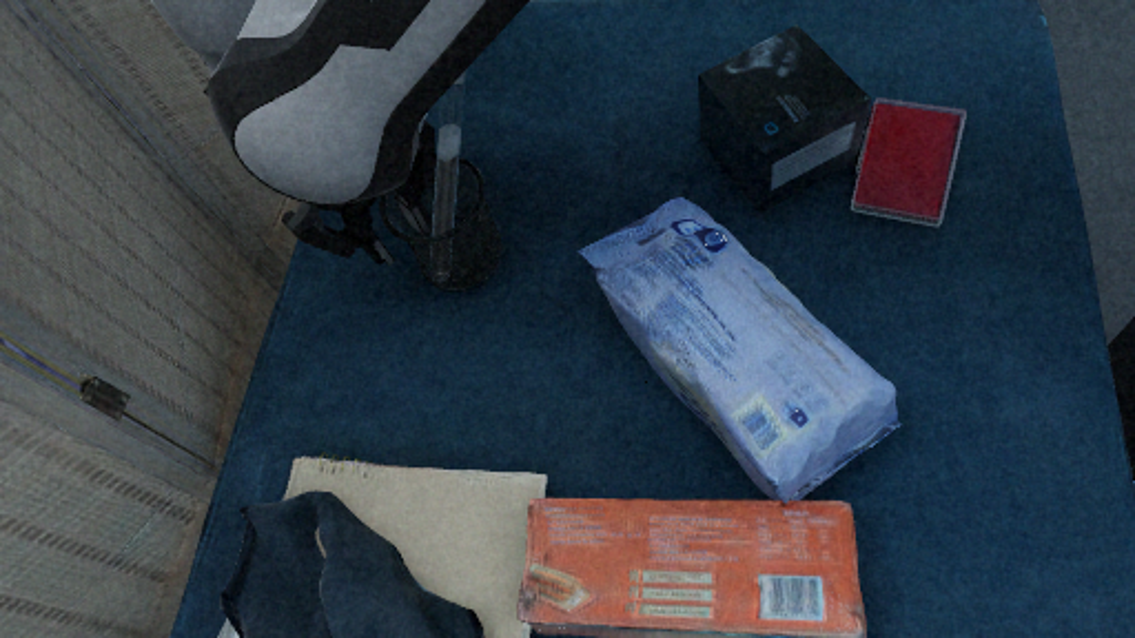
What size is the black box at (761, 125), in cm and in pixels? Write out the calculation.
Actual size ≈ 14.0 cm
Edge pixels: (711, 154), (849, 77)
Size in the image = √((849 − 711)² + (154 − 77)²) = 158 px
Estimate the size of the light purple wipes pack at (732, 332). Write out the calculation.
Actual size ≈ 23.9 cm
Edge pixels: (634, 223), (848, 461)
Size in the image = √((848 − 634)² + (461 − 223)²) = 320 px
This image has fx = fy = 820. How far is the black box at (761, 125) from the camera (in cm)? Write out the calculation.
Distance = focal length × actual size ÷ size in the image = 820 × 14.0 ÷ 158 = 72.7 cm
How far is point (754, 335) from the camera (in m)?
0.58
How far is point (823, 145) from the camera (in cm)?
70.3
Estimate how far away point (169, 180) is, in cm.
108.2
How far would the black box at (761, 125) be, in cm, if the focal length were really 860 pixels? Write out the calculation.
Distance = focal length × actual size ÷ size in the image = 860 × 14.0 ÷ 158 = 76.2 cm
